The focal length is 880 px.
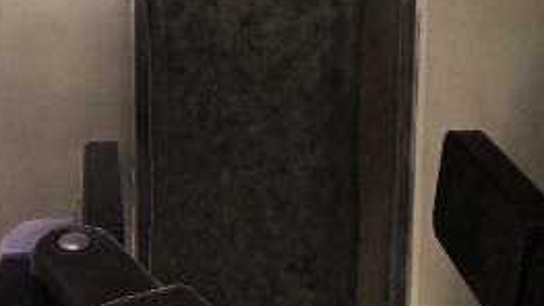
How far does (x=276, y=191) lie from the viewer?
0.185 m

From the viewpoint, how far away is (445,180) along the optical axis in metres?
0.171

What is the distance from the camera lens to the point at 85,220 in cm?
12.9

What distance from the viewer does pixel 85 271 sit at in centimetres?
11.1

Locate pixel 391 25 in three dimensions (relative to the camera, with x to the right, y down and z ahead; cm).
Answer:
(2.4, -2.6, 19.0)

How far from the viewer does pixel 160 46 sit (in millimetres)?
190

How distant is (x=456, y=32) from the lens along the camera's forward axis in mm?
573

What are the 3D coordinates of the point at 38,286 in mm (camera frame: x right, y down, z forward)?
(-32, 18, 117)

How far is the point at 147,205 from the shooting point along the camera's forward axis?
205 mm

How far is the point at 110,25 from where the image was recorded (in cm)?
19.2

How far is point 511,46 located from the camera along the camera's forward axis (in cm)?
73.7

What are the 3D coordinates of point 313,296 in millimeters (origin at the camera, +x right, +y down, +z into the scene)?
(8, 29, 183)
